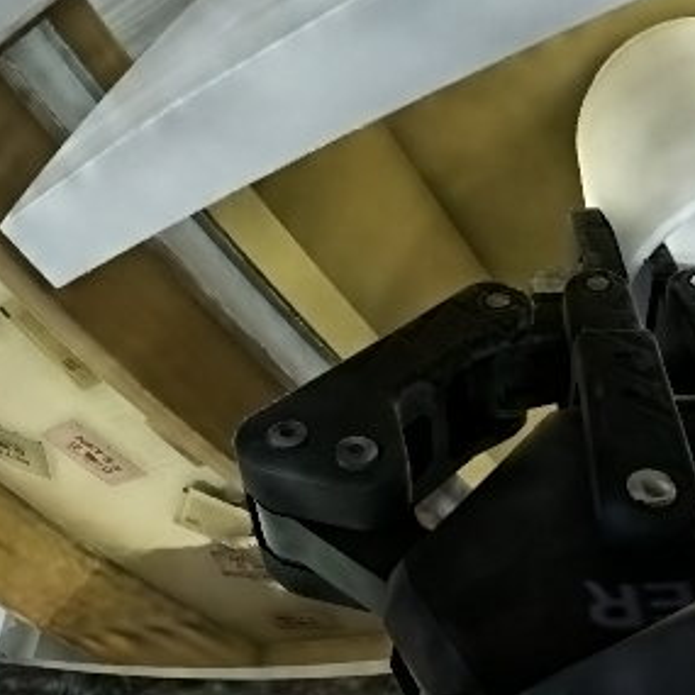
the spot at (503, 367) camera depth (centimetres): 12.0
closest to lens, the spot at (445, 167) or the spot at (28, 110): spot at (28, 110)
measured depth of the spot at (301, 657) (centimetres): 60.6
